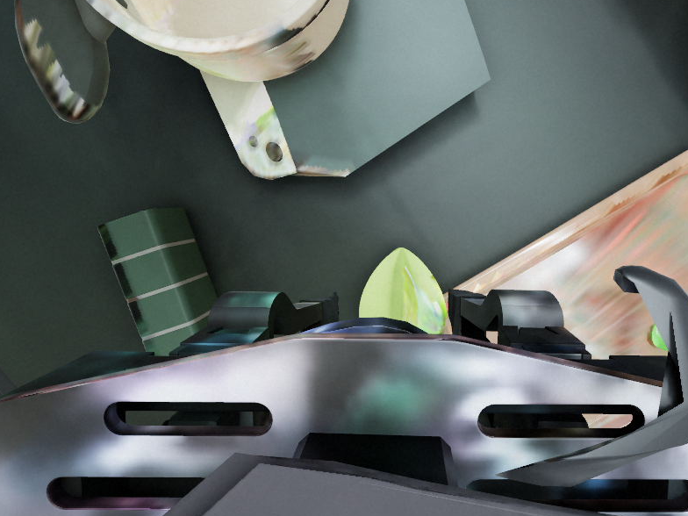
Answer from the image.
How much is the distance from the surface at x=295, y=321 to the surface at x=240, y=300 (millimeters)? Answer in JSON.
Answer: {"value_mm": 23}
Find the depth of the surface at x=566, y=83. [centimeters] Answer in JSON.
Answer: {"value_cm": 20.3}
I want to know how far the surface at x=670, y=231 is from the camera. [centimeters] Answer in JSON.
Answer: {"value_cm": 20.4}
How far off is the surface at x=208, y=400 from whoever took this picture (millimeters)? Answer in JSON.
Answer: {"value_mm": 74}
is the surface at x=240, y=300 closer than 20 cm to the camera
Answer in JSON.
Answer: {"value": true}
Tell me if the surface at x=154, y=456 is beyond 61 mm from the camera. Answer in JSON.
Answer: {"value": true}
